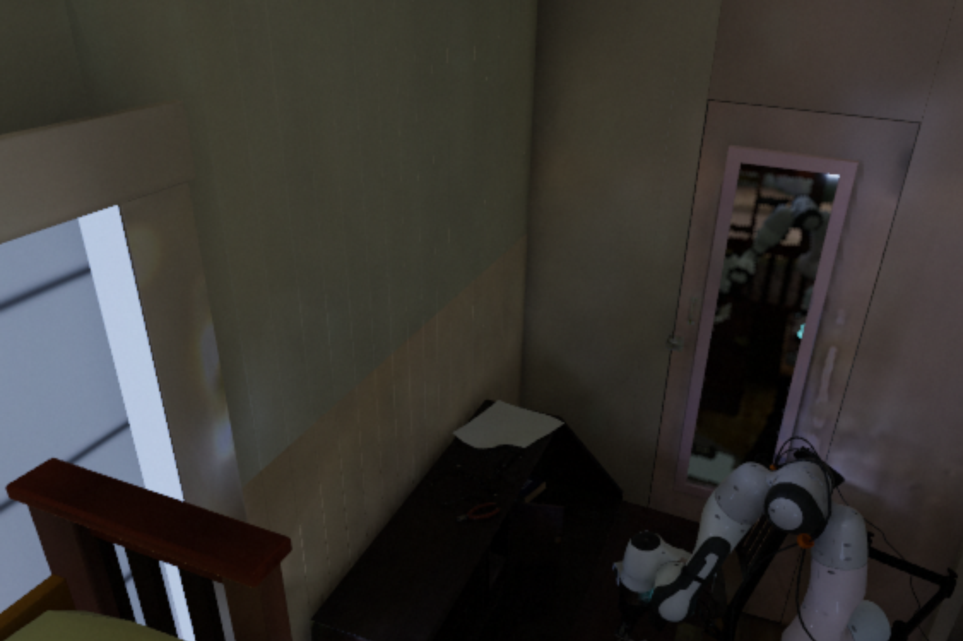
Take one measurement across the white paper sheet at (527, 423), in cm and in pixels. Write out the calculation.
Physical size ≈ 31.0 cm
Edges: (465, 423), (562, 423)
Size in pixels = 562 − 465 = 97 px
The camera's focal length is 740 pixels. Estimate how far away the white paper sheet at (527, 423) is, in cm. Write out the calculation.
Distance = focal length × physical size ÷ size in pixels = 740 × 31.0 ÷ 97 = 236.5 cm
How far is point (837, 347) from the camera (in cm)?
247.0
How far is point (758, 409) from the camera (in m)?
2.646
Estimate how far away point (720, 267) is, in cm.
244.6
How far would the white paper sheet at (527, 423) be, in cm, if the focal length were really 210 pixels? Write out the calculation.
Distance = focal length × physical size ÷ size in pixels = 210 × 31.0 ÷ 97 = 67.1 cm
